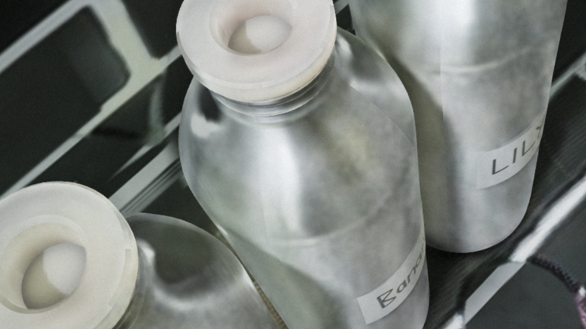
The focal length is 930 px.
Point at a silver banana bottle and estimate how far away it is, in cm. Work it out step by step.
Location: (349, 244)
Edge pixels: (227, 241), (418, 175)
Size in the image = √((418 - 227)² + (241 - 175)²) = 202 px
Real size ≈ 5.4 cm
Distance = focal length · real size / size in the image = 930 · 5.4 / 202 = 24.9 cm
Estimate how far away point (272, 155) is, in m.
0.21
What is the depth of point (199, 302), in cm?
20.1
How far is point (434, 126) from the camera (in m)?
0.28
